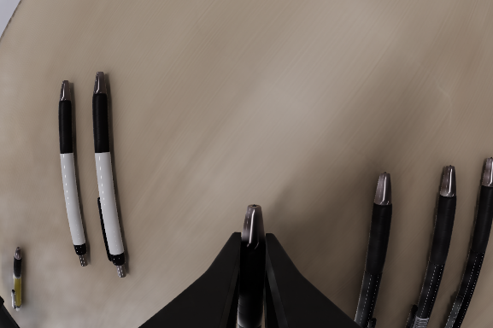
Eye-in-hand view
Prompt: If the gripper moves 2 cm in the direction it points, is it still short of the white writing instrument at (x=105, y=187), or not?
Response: Yes.

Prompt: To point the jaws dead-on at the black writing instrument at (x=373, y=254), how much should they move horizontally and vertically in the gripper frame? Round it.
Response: Right 6 cm, down 2 cm.

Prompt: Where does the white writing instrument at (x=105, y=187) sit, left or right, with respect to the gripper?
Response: Left.

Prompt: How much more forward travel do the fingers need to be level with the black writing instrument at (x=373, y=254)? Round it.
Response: 1 cm.

